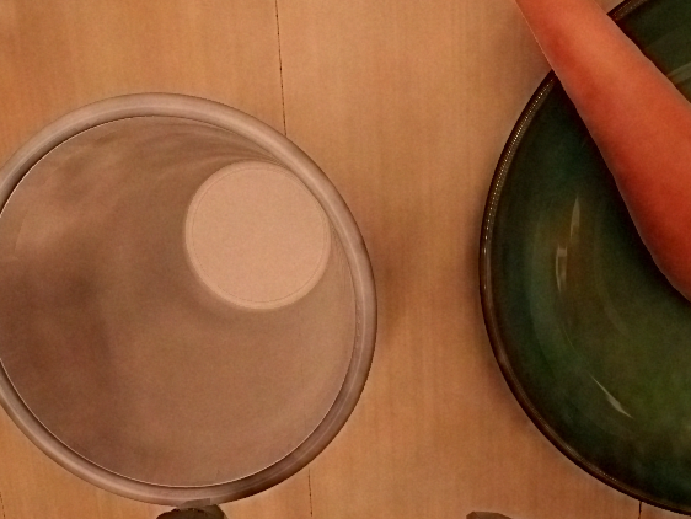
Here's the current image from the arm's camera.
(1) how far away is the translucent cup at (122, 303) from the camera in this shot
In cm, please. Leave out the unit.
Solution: 21.9
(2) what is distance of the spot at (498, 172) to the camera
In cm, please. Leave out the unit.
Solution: 22.3
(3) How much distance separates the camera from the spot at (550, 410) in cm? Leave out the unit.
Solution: 24.5
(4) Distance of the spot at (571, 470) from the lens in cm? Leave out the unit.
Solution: 28.6
